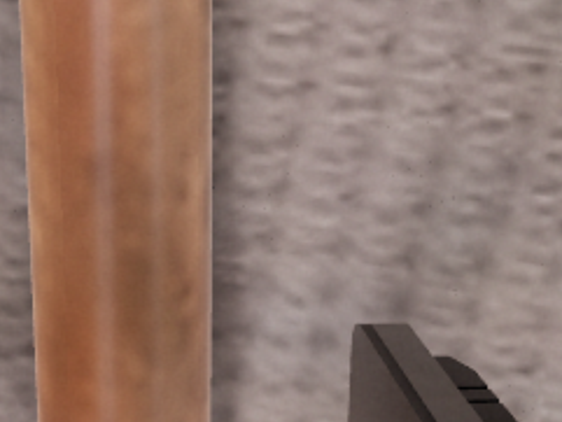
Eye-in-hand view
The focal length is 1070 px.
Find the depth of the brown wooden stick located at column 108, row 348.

Estimated at 5.6 inches.

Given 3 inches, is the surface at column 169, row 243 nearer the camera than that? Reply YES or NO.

NO

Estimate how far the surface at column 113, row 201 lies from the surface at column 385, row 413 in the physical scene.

1.7 inches or so.

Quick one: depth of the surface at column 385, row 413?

About 5.3 inches.

